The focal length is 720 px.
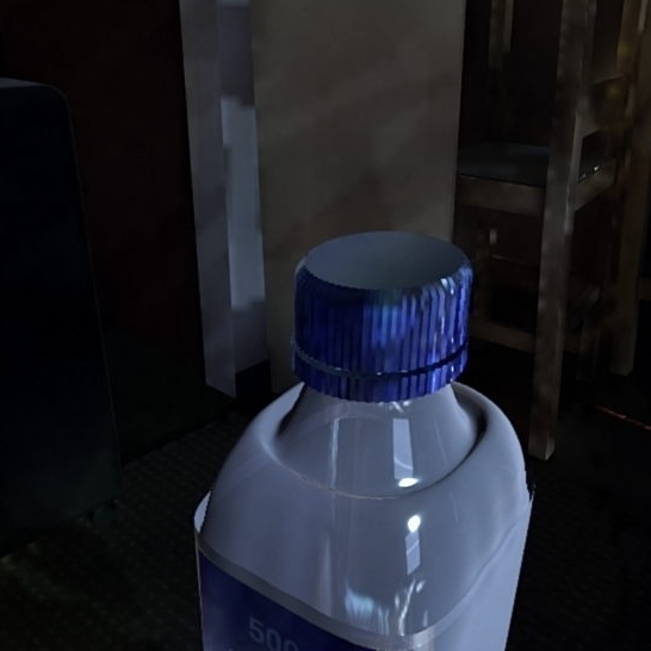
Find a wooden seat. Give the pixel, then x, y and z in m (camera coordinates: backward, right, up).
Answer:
(552, 190), at (-1.365, 0.439, 0.262)

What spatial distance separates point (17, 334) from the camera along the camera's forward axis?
44.79 inches

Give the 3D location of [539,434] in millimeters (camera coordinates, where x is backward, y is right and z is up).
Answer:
(-1567, 477, -243)

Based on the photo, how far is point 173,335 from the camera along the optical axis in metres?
2.00

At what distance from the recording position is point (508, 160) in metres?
1.64

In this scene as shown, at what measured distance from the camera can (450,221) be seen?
1.38 meters

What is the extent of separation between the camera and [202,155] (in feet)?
5.35

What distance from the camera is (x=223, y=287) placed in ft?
5.63

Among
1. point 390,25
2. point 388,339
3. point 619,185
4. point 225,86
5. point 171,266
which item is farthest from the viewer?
point 171,266

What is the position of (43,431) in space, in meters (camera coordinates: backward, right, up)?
(-1.216, -0.463, -0.174)

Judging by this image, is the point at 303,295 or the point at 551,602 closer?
the point at 303,295

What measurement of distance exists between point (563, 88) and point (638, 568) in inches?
34.93

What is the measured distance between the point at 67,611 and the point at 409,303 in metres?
1.29

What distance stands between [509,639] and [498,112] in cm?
126.5

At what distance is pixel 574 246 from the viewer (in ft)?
6.42

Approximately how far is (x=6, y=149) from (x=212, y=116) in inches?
23.26

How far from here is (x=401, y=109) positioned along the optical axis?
136.5 centimetres

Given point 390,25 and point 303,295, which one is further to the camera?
point 390,25
